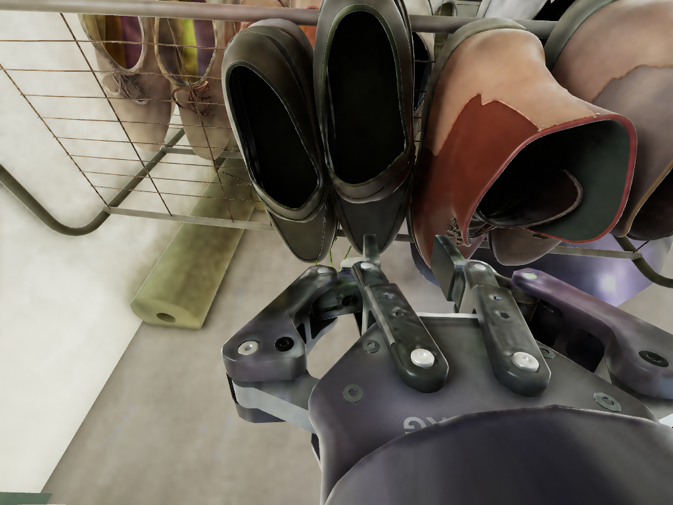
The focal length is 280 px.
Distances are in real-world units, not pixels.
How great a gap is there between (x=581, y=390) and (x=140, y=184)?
71.9cm

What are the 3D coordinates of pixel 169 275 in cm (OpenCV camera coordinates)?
(-34.1, 4.6, 57.6)

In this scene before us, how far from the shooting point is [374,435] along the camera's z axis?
0.061 metres

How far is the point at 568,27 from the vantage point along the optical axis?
22.7 centimetres

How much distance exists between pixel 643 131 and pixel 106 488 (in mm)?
754

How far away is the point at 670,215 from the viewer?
0.683 ft

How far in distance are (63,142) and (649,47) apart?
2.152 ft

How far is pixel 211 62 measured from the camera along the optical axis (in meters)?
0.390

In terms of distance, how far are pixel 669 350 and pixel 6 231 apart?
59.4 centimetres

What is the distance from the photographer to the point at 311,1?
34.6 cm

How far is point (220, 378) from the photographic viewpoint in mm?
551

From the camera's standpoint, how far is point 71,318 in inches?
18.26

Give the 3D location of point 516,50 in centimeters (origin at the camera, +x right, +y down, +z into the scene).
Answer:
(12.2, -13.6, 19.1)

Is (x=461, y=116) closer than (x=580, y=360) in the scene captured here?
No

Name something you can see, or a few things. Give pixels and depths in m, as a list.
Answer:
- dark loafer (346, 72): 0.262 m
- shoe rack (212, 14): 0.265 m
- reddish-brown shoe (482, 79): 0.198 m
- rolled mat (182, 276): 0.583 m

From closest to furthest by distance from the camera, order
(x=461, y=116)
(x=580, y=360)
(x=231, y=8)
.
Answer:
(x=580, y=360)
(x=461, y=116)
(x=231, y=8)

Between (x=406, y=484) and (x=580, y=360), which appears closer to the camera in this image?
(x=406, y=484)

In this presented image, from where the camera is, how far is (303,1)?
1.146 feet
